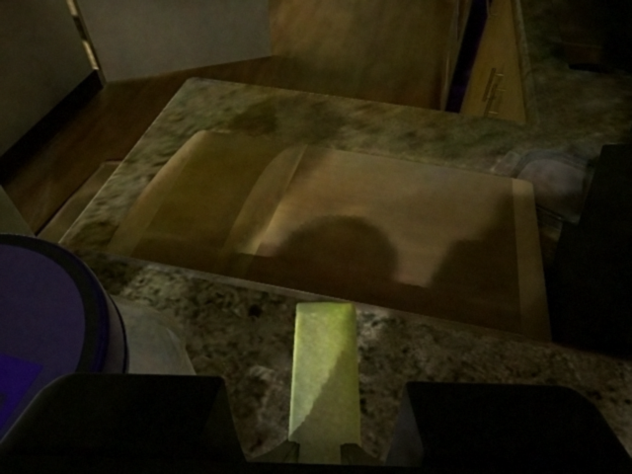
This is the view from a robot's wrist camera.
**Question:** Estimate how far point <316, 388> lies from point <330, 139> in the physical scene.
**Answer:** Just about 575 mm.

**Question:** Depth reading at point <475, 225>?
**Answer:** 549 mm or so.

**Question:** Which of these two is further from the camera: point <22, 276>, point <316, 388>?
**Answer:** Point <22, 276>, by depth.

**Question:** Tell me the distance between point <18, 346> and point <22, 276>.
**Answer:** Somewhere around 30 mm.

